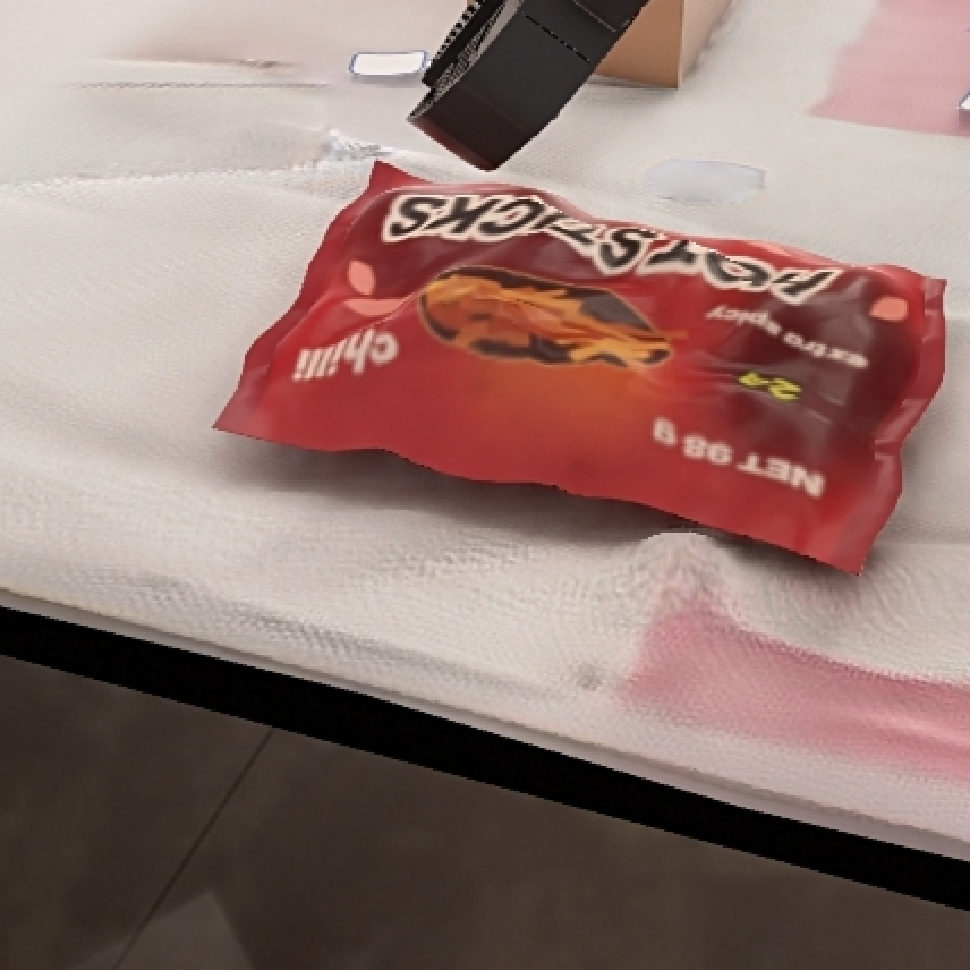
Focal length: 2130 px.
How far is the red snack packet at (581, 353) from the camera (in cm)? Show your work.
Real span ~ 20.3 cm
Edge pixels: (301, 290), (912, 428)
Apparent span = sqrt((912 - 301)**2 + (428 - 290)**2) = 626 px
Depth = focal length * real span / apparent span = 2130 * 20.3 / 626 = 69.1 cm
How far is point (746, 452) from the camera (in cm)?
62.8
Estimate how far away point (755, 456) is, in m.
0.627
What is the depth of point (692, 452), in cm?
62.6
